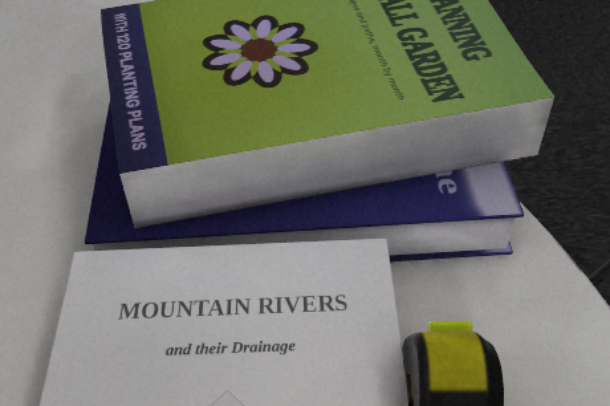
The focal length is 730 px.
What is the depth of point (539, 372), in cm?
39.8
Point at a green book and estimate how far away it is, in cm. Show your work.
Location: (345, 80)
Opposite edges: (112, 119), (522, 51)
Span in the image = √((522 - 112)² + (119 - 51)²) = 416 px
Physical span ≈ 25.3 cm
Depth = focal length × physical span / span in the image = 730 × 25.3 / 416 = 44.4 cm
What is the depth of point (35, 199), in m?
0.512
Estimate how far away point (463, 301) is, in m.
0.432
